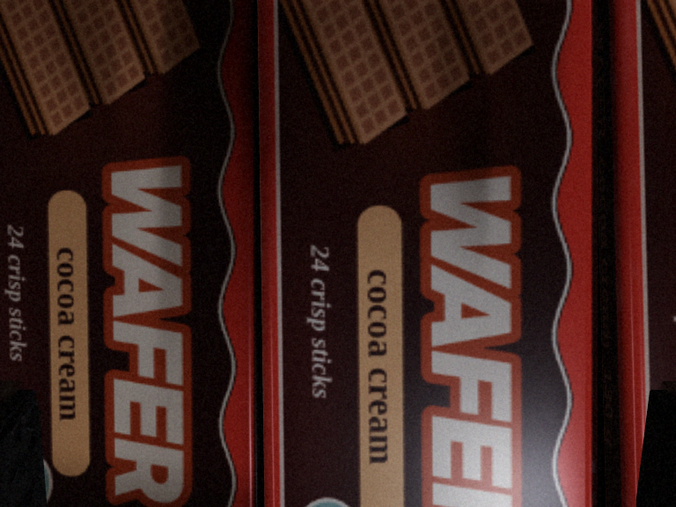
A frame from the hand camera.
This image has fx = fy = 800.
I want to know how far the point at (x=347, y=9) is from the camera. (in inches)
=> Roughly 7.9 in from the viewpoint.
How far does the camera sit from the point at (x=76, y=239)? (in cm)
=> It's roughly 22.6 cm from the lens.
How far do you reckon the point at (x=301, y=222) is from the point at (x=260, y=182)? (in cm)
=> Around 1.5 cm, point to point.
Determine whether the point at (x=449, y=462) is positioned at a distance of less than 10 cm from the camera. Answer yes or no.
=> No
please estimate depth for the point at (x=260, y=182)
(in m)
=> Approximately 0.205 m.
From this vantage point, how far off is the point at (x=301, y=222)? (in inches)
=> I'd estimate 8.0 in.
